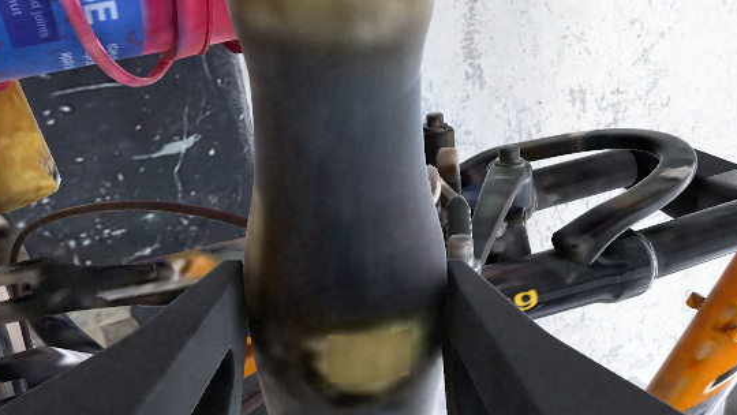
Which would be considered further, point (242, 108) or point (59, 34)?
point (242, 108)

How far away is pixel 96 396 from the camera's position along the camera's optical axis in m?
0.070

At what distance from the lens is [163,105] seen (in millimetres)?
664

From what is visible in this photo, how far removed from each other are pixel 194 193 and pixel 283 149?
0.635 m

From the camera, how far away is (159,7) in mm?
383

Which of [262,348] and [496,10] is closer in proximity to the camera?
[262,348]

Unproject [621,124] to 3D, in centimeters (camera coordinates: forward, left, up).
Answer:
(93.4, -31.6, 10.3)

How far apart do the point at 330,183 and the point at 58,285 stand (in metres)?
0.333

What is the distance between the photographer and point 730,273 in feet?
1.730

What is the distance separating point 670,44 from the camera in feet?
3.041

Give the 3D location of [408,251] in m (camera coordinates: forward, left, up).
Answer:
(0.102, -0.006, -0.006)

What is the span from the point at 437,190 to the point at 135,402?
21.3 centimetres

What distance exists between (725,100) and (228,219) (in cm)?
91.3

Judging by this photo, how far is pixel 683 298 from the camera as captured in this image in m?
1.110

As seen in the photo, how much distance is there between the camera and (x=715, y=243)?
15.55 inches

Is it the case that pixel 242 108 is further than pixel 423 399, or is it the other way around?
pixel 242 108

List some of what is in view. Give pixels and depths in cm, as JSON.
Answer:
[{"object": "black suspension fork", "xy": [703, 195], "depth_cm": 46.6}, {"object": "screwdriver", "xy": [377, 245], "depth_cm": 9.8}]

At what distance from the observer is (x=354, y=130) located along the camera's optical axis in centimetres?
8.6
